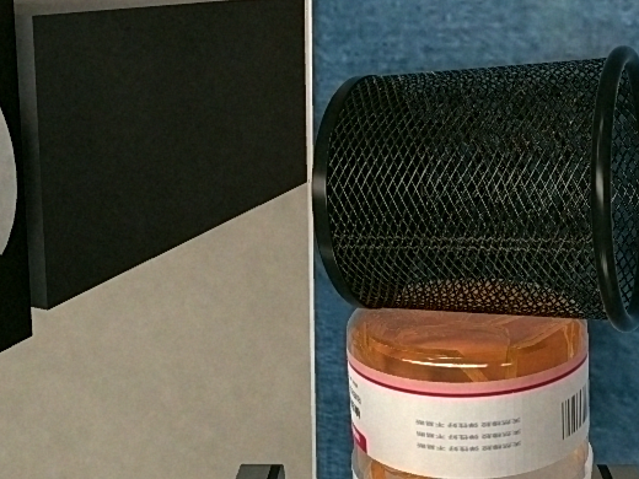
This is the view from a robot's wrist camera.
Operator: Measured from the camera, is the black mesh pencil cup near (377, 243) farther than the spot at pixel (181, 96)?
(A) Yes
(B) No
Robot: (B) No
Operator: how far between the black mesh pencil cup near (377, 243) and the spot at pixel (181, 96)
(A) 25.1 cm
(B) 51.1 cm
(C) 12.3 cm
Robot: (A) 25.1 cm
Operator: Tell me the distance from the viewpoint to the spot at pixel (329, 35).
(A) 37.4 cm
(B) 149.1 cm
(C) 297.9 cm
(D) 74.6 cm
Robot: (A) 37.4 cm
Operator: distance from camera to the spot at pixel (626, 377)?
(A) 10.4 cm
(B) 5.6 cm
(C) 19.3 cm
(D) 36.0 cm
Robot: (D) 36.0 cm
Operator: What's the camera depth reading for the spot at pixel (506, 155)?
(A) 155.5 cm
(B) 58.2 cm
(C) 95.2 cm
(D) 35.6 cm
Robot: (D) 35.6 cm
